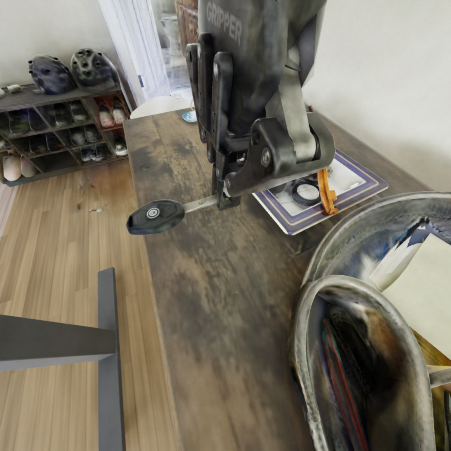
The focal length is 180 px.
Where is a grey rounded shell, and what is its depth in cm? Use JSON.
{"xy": [92, 62], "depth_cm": 103.7}
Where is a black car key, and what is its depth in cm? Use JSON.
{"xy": [146, 223], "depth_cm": 14.3}
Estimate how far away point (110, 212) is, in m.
1.181
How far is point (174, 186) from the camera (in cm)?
24.0
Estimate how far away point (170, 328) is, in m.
0.148
